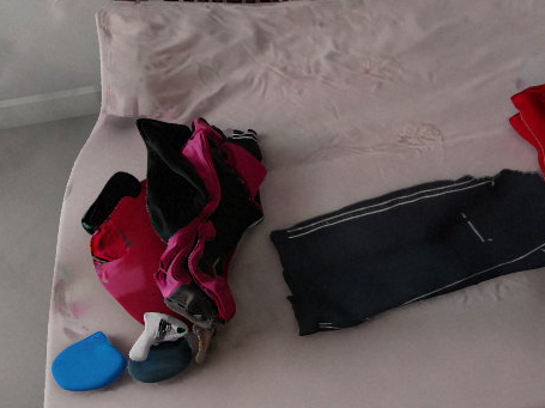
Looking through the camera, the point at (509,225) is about 1.38m away.
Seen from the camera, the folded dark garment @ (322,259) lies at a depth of 1.36m.
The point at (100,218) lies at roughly 1.41m from the camera.
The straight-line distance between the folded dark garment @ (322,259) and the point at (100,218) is 0.50m.
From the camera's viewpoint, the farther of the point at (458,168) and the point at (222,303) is the point at (458,168).
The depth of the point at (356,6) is 2.04m.
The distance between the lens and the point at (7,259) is 2.10m.
